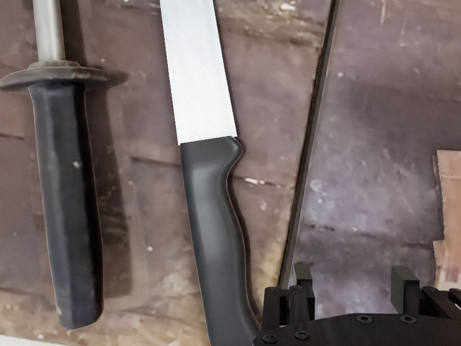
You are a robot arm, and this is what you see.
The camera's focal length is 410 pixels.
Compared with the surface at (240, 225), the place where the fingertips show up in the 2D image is lower.
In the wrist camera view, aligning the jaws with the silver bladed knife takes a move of 7.7 centimeters to the left and 7.0 centimeters up.
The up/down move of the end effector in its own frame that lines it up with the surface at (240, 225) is 1.6 centimeters up.
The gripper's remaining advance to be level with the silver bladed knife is 3.8 centimeters.
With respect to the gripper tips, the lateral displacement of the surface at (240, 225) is 5.4 centimeters to the left.
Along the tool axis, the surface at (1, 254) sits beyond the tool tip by 4.1 centimeters.
